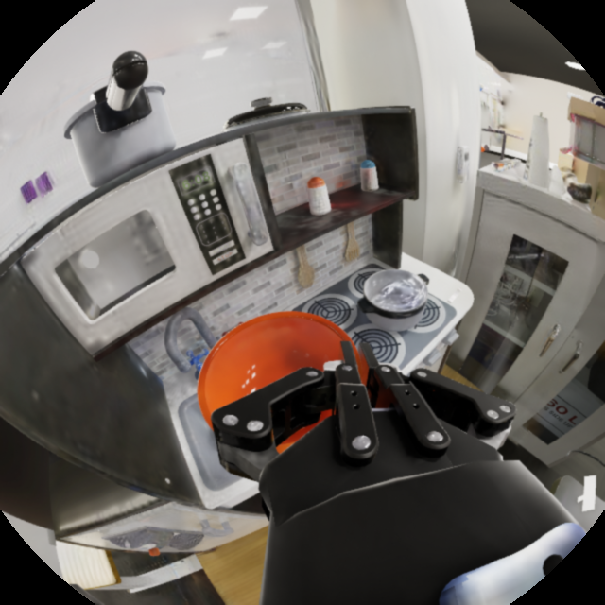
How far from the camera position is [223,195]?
248mm

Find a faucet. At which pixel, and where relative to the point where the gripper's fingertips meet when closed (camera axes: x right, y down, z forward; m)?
(176,321), offset (-0.207, -0.009, 0.149)

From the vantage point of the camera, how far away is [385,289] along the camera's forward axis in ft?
1.70

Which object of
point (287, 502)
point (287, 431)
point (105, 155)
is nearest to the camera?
point (287, 502)

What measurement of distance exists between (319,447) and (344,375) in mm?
46

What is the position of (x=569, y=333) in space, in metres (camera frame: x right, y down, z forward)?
(0.821, 0.094, 0.458)

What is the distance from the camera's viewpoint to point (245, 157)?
0.24 meters

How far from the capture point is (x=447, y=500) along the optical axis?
1.03 inches

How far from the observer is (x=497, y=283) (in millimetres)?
648

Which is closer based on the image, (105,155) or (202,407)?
(202,407)

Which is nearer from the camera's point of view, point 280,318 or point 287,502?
point 287,502

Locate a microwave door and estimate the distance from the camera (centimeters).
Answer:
(203, 227), 25.4 centimeters

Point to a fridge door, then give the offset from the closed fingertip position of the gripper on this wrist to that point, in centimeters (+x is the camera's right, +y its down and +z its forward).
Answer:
(170,517), offset (-21.4, 25.9, 5.5)

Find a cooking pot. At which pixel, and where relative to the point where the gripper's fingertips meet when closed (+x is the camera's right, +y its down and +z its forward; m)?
[392,288], offset (0.159, -0.065, 0.349)

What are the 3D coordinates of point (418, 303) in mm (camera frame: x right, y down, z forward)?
(235, 3, 476)

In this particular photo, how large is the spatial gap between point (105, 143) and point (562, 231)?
894 millimetres

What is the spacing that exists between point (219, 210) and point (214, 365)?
0.559ft

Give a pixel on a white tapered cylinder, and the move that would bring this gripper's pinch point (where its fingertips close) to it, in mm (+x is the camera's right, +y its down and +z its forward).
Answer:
[540, 160], offset (595, -412, 208)

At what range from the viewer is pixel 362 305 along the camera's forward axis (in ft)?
1.43

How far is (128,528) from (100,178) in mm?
454

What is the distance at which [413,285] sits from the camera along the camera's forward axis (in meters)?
0.48

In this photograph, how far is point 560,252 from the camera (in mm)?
416
